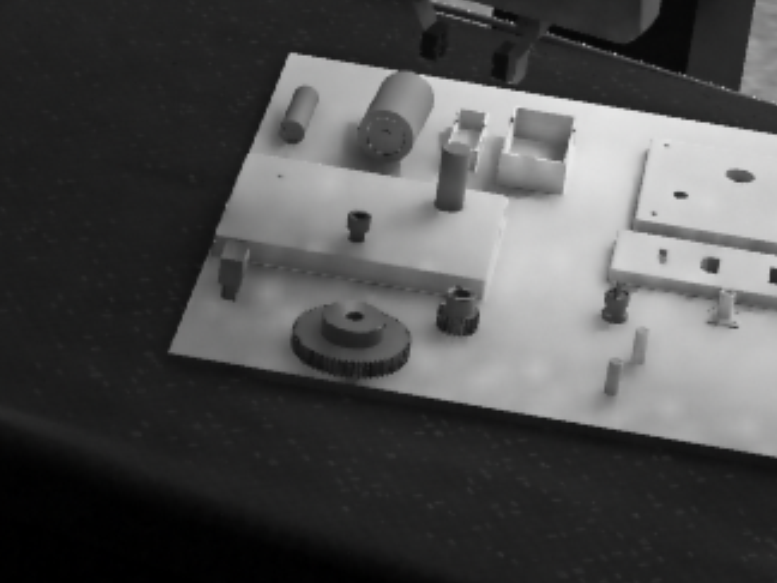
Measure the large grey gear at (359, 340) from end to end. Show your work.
Physical size: about 6.3 cm
Opposite edges: (292, 327), (409, 351)
Apparent size = sqrt((409 - 292)^2 + (351 - 327)^2) = 119 px
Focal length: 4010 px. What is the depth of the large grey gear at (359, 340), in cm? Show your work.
Distance from the camera = focal length * physical size / apparent size = 4010 * 6.3 / 119 = 212.3 cm
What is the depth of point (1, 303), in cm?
211.9
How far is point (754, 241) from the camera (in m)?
2.273
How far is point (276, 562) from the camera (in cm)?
196.0
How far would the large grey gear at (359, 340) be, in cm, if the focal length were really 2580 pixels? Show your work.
Distance from the camera = focal length * physical size / apparent size = 2580 * 6.3 / 119 = 136.6 cm
